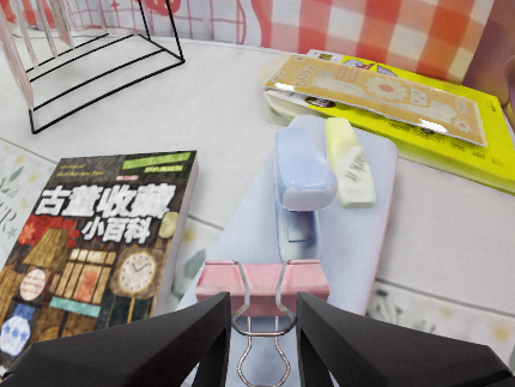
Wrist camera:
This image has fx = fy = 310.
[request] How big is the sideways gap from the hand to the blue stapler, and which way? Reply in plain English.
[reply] The left/right displacement of the blue stapler relative to the tool tip is 16 mm right.
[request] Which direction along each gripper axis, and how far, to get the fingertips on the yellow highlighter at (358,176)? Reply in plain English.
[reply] Measured from the fingertips in the gripper frame, the yellow highlighter at (358,176) lies 57 mm right, 33 mm up and 88 mm forward.
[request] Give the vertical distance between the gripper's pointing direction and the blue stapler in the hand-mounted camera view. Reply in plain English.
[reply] In the gripper's frame, the blue stapler sits relative to its pointing line, up or down, at 42 mm up.
